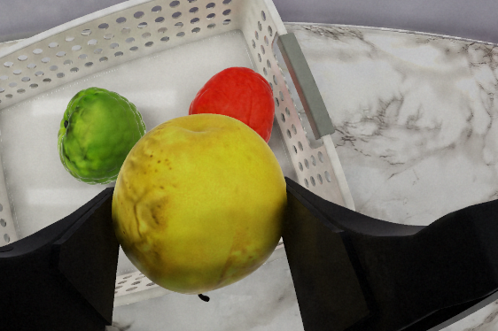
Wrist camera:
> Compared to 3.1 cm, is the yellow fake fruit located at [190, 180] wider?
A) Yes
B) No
A
